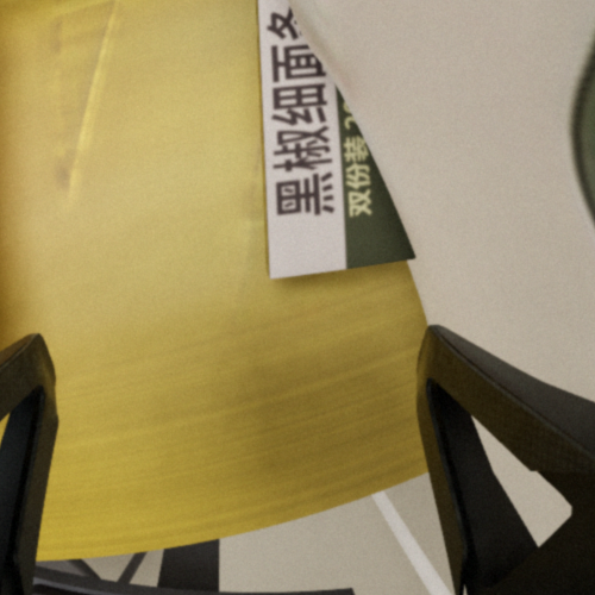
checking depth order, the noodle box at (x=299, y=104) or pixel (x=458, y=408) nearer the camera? pixel (x=458, y=408)
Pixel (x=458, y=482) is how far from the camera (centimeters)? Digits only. 8.8
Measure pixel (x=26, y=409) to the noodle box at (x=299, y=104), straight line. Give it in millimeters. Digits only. 148
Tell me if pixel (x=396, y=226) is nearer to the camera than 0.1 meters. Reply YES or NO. NO
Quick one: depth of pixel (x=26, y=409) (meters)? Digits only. 0.088
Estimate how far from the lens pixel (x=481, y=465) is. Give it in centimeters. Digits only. 9.0
